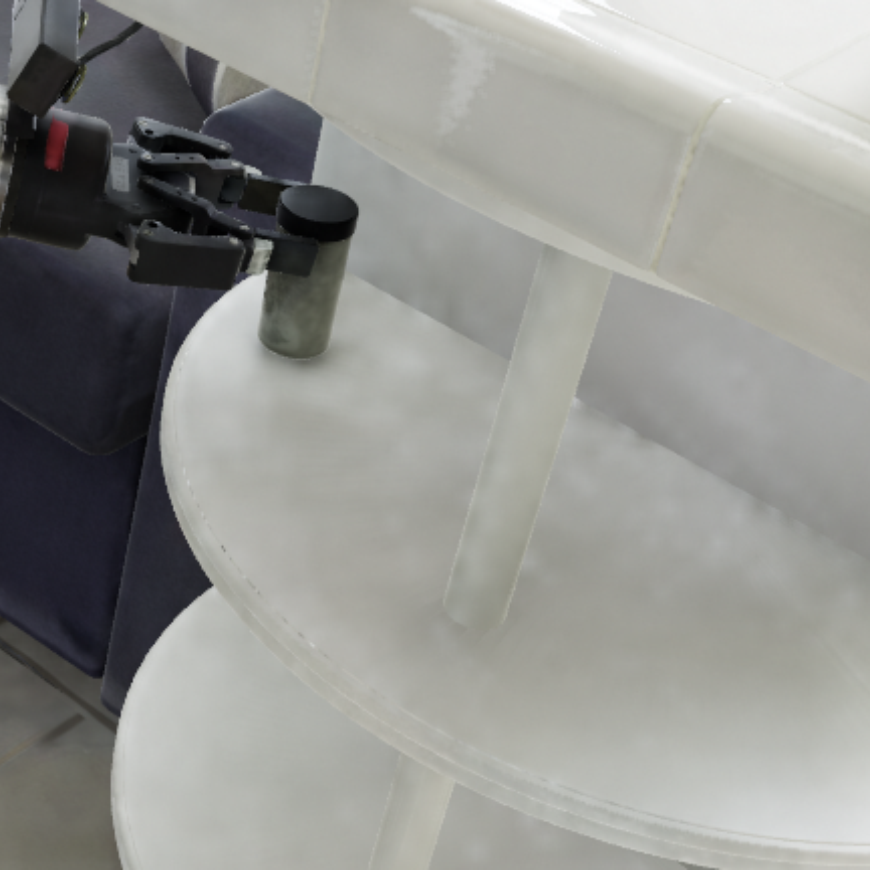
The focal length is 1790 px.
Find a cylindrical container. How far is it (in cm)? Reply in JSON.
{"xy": [309, 315], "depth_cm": 101.1}
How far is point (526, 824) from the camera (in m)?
1.13
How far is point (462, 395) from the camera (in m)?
1.02
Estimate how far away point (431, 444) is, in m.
0.98
